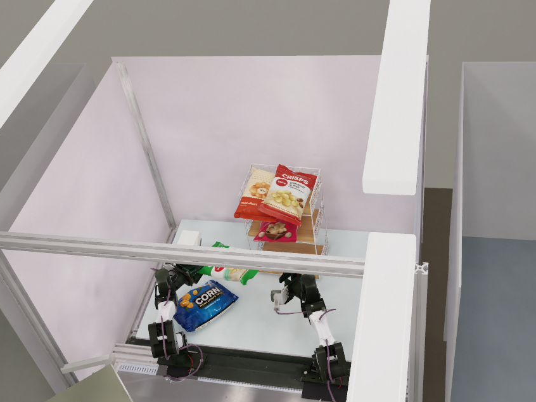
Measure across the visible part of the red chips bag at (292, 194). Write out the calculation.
Physical size: about 15.6 cm
Endpoints: (270, 186), (306, 200)
Apparent size = sqrt((306 - 270)^2 + (200 - 186)^2) = 39 px
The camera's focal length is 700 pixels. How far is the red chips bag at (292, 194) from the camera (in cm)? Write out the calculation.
Distance = focal length * physical size / apparent size = 700 * 15.6 / 39 = 280.0 cm
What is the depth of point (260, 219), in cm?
279.0
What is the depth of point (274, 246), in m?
3.254
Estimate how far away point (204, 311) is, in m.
2.988
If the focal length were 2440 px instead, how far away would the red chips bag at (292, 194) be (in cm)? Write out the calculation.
Distance = focal length * physical size / apparent size = 2440 * 15.6 / 39 = 976.0 cm
